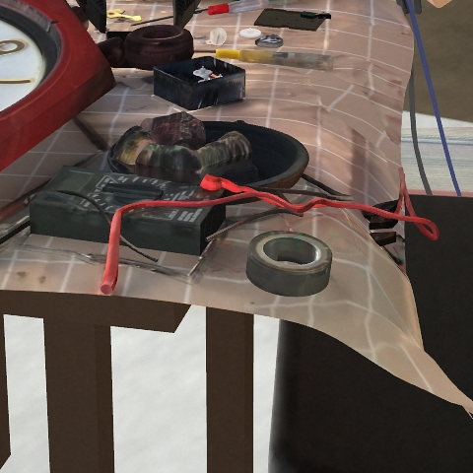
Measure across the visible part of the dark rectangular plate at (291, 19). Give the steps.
Actual size ~ 6.1 cm
Edges: (258, 17), (323, 22)
Size in the image = sqrt((323 - 258)**2 + (22 - 17)**2) = 65 px
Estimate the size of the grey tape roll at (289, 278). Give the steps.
Actual size ~ 5.7 cm
Edges: (247, 258), (330, 268)
Size in the image = sqrt((330 - 247)**2 + (268 - 258)**2) = 84 px
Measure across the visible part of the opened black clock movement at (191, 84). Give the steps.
Actual size ~ 7.8 cm
Edges: (153, 92), (245, 74)
Size in the image = sqrt((245 - 153)**2 + (92 - 74)**2) = 94 px
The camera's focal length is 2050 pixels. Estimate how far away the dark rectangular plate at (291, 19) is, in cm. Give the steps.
Distance from the camera = focal length * actual size / size in the image = 2050 * 6.1 / 65 = 192.4 cm
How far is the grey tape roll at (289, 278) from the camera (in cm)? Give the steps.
Distance from the camera = focal length * actual size / size in the image = 2050 * 5.7 / 84 = 139.1 cm
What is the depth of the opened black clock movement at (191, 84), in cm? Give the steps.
Distance from the camera = focal length * actual size / size in the image = 2050 * 7.8 / 94 = 170.1 cm
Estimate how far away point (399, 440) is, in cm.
160.2
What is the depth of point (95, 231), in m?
1.421
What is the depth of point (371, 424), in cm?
162.6
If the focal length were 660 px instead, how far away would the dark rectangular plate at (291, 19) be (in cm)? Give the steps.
Distance from the camera = focal length * actual size / size in the image = 660 * 6.1 / 65 = 61.9 cm
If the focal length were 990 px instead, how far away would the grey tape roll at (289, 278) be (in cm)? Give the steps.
Distance from the camera = focal length * actual size / size in the image = 990 * 5.7 / 84 = 67.2 cm
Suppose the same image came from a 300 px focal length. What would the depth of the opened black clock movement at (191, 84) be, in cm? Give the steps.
Distance from the camera = focal length * actual size / size in the image = 300 * 7.8 / 94 = 24.9 cm
